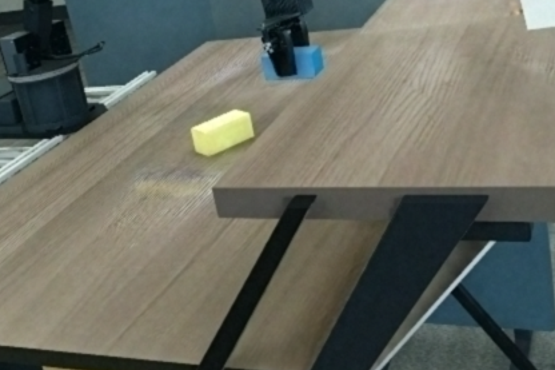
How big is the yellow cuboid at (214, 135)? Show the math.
True size ≈ 6.6 cm
Endpoints: (195, 144), (250, 121)
Apparent size = √((250 − 195)² + (144 − 121)²) = 60 px
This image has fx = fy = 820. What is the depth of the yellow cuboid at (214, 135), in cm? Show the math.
Distance = focal length × true size ÷ apparent size = 820 × 6.6 ÷ 60 = 90.2 cm
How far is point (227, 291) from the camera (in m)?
0.613
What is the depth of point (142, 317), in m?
0.603
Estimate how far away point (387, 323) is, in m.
0.451
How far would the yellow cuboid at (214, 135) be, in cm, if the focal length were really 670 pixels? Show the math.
Distance = focal length × true size ÷ apparent size = 670 × 6.6 ÷ 60 = 73.7 cm
